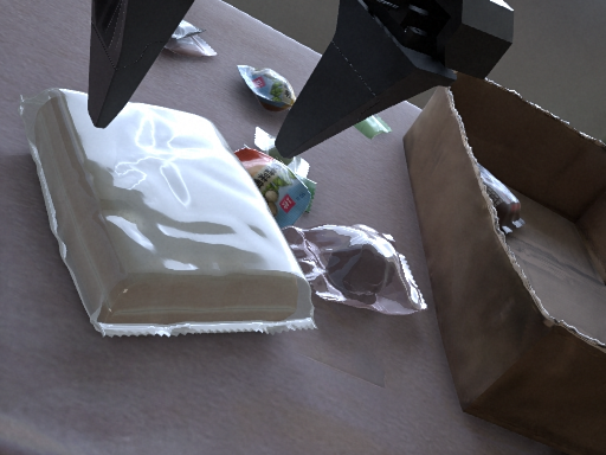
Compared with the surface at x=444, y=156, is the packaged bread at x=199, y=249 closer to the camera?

yes

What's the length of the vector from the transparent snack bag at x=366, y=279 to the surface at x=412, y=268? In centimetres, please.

8.3 centimetres

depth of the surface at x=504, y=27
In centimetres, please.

30.0 centimetres

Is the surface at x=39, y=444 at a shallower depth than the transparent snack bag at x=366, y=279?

yes

